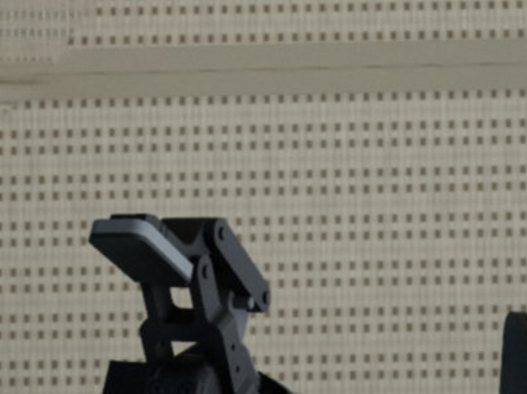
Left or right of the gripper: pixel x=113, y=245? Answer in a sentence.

To bring the tool in line with pixel x=113, y=245, nudge it left.

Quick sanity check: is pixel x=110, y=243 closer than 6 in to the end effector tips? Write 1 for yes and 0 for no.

0

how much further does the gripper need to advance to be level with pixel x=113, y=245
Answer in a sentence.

The approach depth from the fingertips to pixel x=113, y=245 is about 18.1 cm.

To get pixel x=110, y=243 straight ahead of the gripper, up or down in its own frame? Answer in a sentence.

For pointing at pixel x=110, y=243, the required vertical shift in gripper coordinates is down.

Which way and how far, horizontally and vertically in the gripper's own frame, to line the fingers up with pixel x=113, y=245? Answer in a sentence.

Aligning the claw with pixel x=113, y=245 in the end effector's frame takes 3.1 cm to the left and 4.5 cm down.

